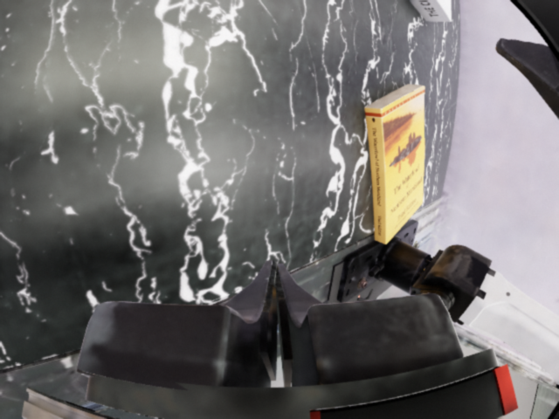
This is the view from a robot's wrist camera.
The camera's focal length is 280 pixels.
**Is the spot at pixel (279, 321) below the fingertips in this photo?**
Yes.

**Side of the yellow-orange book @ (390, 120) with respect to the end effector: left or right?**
Right.

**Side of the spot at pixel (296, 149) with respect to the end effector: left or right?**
Right.

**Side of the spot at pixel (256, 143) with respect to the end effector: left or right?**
Left.

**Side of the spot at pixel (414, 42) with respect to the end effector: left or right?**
Right.

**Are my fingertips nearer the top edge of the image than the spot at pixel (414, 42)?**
No.

